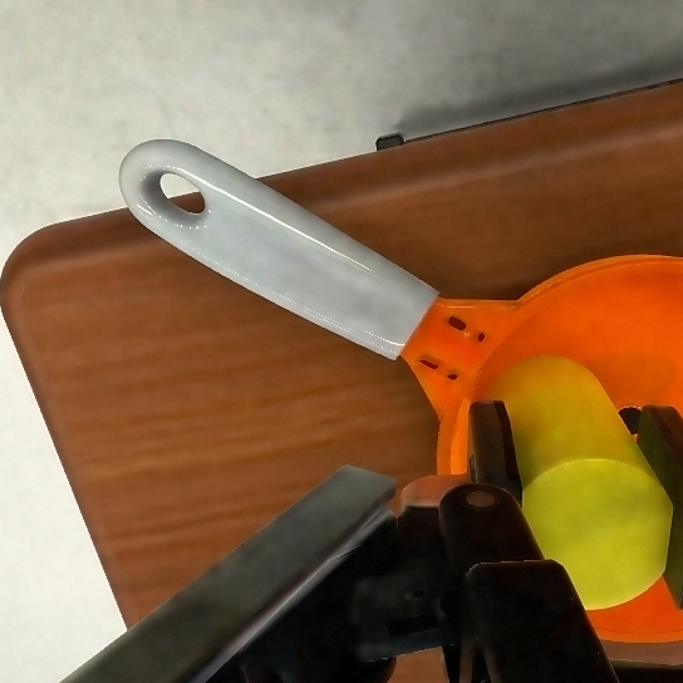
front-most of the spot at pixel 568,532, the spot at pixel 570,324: the spot at pixel 568,532
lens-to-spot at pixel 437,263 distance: 7.7 inches
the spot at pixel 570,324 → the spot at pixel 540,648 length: 4.6 inches
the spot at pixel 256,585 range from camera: 3.9 inches
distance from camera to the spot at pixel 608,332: 7.6 inches
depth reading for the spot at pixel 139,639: 3.5 inches
